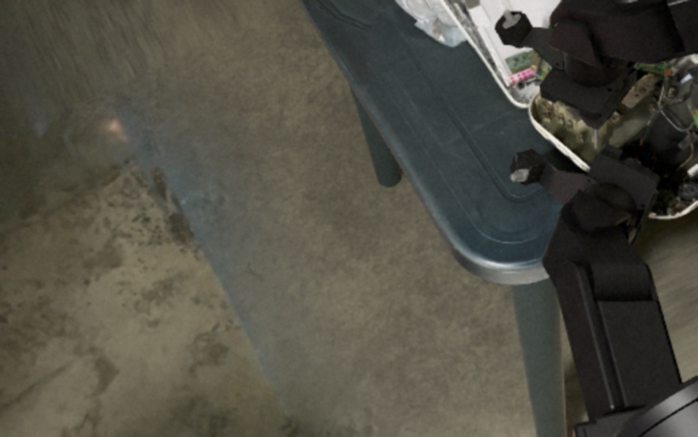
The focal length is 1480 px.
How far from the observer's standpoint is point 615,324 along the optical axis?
4.239 ft

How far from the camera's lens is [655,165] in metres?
1.54

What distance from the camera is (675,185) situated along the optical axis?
5.001 feet

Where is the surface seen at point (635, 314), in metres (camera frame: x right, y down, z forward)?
(0.253, 0.085, 1.305)

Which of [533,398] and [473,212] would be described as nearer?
[473,212]

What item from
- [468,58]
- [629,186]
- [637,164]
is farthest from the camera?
[468,58]

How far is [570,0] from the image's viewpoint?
1.33 metres

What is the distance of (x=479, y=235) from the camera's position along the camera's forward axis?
1.54 m

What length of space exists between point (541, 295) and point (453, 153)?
0.23m

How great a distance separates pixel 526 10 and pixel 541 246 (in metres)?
0.29

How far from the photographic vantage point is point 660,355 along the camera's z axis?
4.240 feet

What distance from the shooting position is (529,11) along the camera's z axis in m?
1.64

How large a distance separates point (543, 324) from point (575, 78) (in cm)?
46.1

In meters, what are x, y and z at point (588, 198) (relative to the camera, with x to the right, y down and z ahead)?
(0.224, -0.019, 1.384)

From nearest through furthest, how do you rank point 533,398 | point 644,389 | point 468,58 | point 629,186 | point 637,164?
point 644,389 < point 629,186 < point 637,164 < point 468,58 < point 533,398

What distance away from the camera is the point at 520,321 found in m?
1.80

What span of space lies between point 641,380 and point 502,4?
53.7 centimetres

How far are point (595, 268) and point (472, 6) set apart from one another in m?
0.45

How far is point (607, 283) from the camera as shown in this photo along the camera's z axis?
131.4 cm

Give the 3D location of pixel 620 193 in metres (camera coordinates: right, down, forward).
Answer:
(0.262, -0.024, 1.424)

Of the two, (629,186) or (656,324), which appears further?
(629,186)

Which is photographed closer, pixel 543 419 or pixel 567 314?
pixel 567 314

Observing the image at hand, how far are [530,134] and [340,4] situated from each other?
11.64 inches
